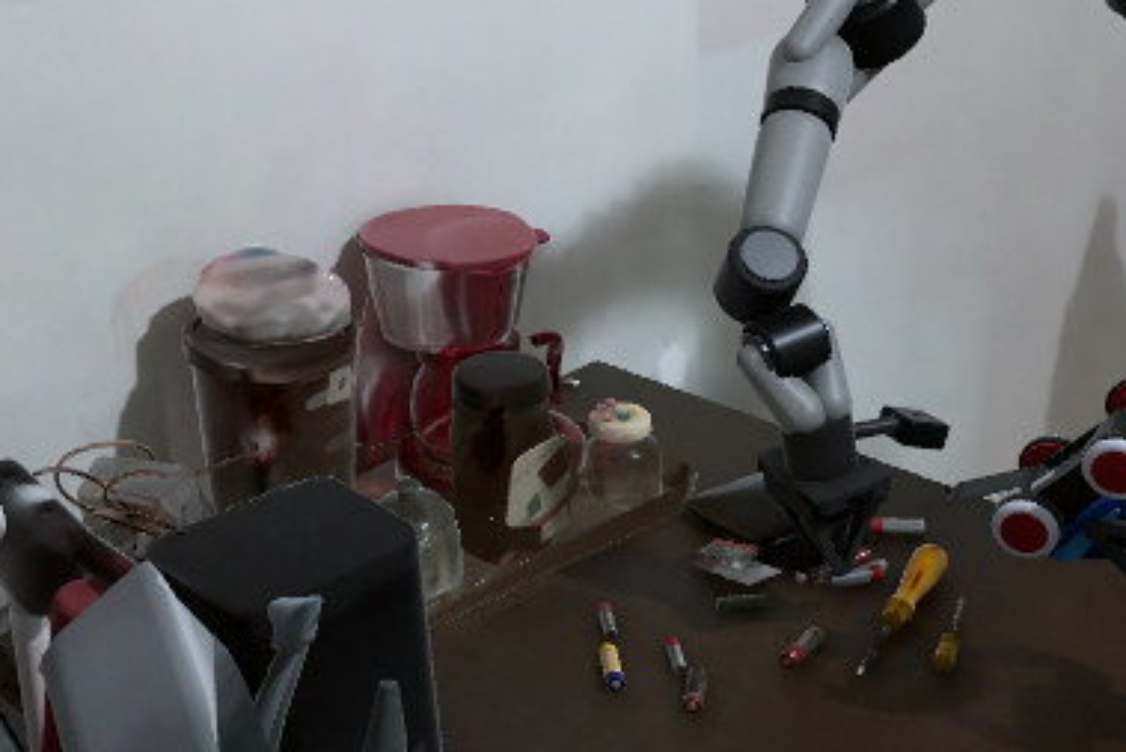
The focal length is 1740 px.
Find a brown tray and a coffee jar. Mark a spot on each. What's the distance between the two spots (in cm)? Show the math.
Brown tray: pixel (485, 578), depth ≈ 151.5 cm
Coffee jar: pixel (515, 518), depth ≈ 155.4 cm
Gap across the image ≈ 5.6 cm
Depth gap = 155.4 − 151.5 = 3.9 cm
Total distance = √(gap across the image² + depth gap²) = √(5.6² + 3.9²) = 6.8 cm
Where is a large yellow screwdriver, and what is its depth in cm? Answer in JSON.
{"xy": [922, 569], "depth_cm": 148.7}
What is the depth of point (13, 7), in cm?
143.3
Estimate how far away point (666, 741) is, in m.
1.337
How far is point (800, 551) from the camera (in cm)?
154.6
